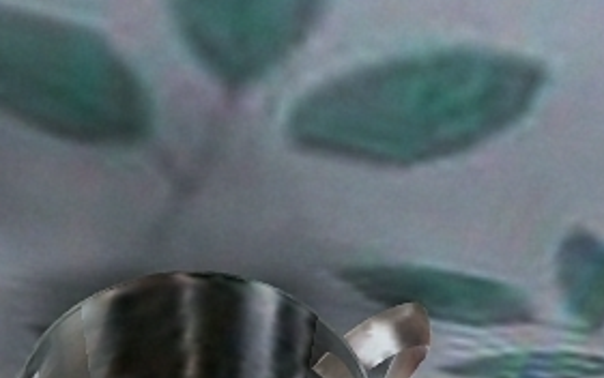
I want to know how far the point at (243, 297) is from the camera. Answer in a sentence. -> Its depth is about 0.216 m.
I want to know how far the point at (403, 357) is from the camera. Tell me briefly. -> Maybe 0.226 m.
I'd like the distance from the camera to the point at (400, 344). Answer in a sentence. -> It's 0.207 m away.
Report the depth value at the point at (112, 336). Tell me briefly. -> About 0.218 m.
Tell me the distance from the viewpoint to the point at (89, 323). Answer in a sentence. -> The camera is 0.209 m from the point at (89, 323).
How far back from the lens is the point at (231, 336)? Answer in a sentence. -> I'd estimate 0.227 m.
